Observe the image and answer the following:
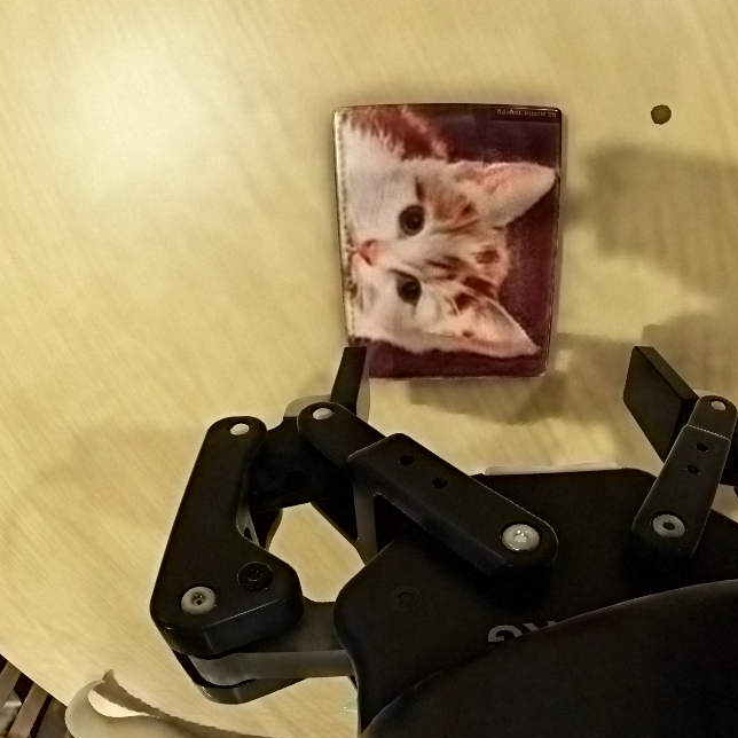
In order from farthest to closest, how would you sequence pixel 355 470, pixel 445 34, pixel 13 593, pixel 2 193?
pixel 13 593
pixel 2 193
pixel 445 34
pixel 355 470

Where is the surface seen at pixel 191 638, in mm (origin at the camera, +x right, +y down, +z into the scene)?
(-27, 40, 64)

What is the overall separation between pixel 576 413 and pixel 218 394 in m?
0.151

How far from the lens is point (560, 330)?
18.2 centimetres

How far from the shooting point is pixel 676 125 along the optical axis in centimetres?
14.3

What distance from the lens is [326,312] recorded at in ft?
0.609

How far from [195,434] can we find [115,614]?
0.187 meters

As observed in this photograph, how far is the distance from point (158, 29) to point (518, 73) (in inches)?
5.04

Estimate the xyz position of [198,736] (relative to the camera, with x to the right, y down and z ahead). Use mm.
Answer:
(-176, 354, 381)

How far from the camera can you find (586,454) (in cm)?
20.7

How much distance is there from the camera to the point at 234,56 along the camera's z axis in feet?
0.478

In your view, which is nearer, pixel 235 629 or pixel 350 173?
pixel 235 629

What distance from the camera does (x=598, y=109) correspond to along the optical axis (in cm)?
14.5

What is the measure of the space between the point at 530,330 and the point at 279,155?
0.109 meters

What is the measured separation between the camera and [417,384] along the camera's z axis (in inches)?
7.73

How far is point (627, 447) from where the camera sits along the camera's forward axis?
205mm

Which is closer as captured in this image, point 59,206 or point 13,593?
point 59,206

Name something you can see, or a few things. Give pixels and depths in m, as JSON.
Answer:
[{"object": "cat picture slab", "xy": [438, 266], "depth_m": 0.167}]
